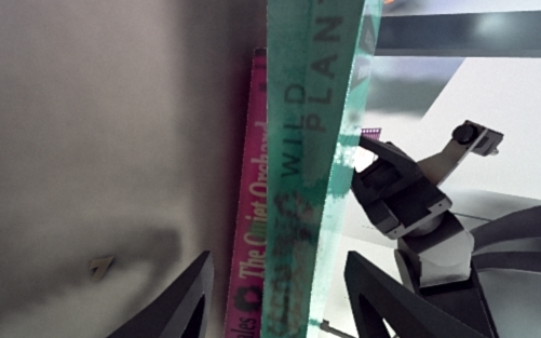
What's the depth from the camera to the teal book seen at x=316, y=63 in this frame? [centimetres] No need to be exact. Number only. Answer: 7
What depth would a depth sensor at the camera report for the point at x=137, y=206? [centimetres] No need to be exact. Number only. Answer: 7
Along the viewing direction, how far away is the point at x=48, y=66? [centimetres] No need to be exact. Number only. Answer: 5
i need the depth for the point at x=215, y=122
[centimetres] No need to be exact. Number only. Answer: 11
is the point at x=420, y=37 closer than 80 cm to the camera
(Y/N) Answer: N
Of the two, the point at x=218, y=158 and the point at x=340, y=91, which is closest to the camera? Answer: point at x=340, y=91
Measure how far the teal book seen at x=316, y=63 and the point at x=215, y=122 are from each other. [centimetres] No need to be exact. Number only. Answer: 6
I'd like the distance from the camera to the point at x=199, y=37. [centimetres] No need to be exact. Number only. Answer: 9
